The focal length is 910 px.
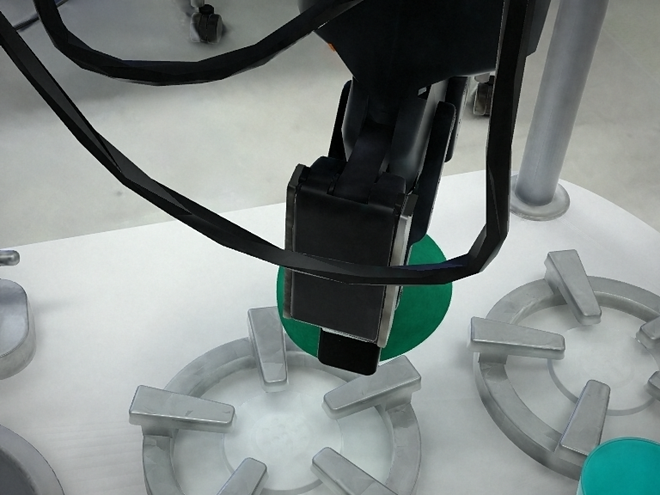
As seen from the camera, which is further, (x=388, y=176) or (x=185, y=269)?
(x=185, y=269)

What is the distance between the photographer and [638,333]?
47.1 cm

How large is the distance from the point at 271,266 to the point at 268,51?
13.95 inches

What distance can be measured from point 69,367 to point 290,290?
0.771 ft

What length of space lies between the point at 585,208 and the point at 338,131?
13.08 inches

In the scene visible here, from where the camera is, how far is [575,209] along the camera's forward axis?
1.878 ft

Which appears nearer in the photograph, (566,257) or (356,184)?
(356,184)

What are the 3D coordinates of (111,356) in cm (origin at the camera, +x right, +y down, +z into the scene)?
(-11.4, 5.6, 47.3)

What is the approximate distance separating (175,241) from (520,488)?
0.796 ft

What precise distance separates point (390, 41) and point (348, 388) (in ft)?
0.743

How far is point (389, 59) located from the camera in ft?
0.800

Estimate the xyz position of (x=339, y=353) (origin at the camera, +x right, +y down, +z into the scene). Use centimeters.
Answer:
(0.3, 3.8, 32.4)

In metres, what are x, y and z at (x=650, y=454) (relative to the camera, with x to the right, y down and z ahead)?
(0.129, 0.083, 0.367)

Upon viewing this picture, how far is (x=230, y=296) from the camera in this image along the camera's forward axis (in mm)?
507

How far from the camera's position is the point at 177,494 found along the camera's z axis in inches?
15.83

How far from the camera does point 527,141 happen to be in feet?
1.796

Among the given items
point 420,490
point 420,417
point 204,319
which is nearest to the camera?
point 420,490

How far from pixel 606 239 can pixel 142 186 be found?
0.414 meters

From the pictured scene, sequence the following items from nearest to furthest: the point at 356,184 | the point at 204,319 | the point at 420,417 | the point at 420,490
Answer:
the point at 356,184
the point at 420,490
the point at 420,417
the point at 204,319

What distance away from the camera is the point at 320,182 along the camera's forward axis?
9.47 inches

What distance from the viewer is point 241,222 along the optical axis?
553 millimetres

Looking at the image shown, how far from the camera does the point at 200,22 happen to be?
153.6 cm

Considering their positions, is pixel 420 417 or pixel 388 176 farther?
pixel 420 417
